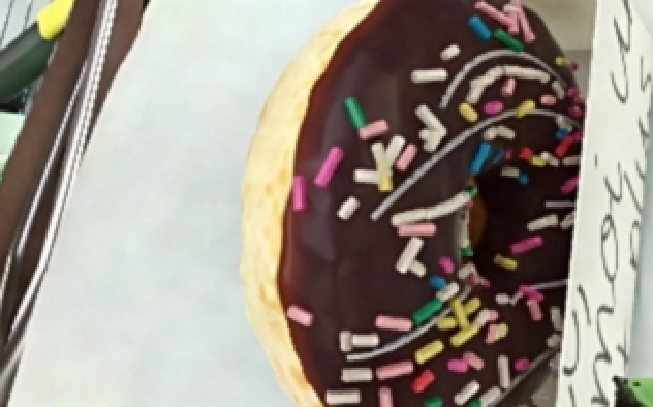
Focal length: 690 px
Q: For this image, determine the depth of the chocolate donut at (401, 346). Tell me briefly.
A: 4.6 inches from the camera.
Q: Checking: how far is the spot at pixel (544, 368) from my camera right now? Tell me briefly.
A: Around 5.9 inches.
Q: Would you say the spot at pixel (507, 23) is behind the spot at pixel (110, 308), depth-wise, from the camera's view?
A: No.
